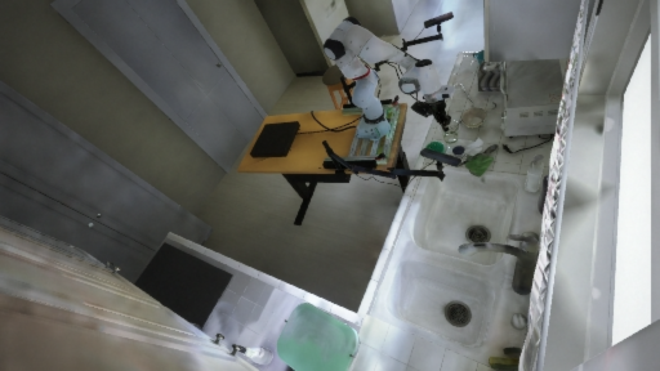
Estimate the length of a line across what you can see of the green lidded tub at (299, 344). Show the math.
Physical size ~ 31.5 cm
Edges: (283, 327), (355, 363)
Apparent size = sqrt((355 - 283)**2 + (363 - 327)**2) = 80 px
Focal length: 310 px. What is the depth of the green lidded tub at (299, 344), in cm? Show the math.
Depth = focal length * physical size / apparent size = 310 * 31.5 / 80 = 122.1 cm
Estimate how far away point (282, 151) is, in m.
2.219
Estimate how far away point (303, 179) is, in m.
2.530
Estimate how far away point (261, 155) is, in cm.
231.7
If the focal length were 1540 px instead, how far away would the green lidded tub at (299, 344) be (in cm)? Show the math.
Depth = focal length * physical size / apparent size = 1540 * 31.5 / 80 = 606.4 cm
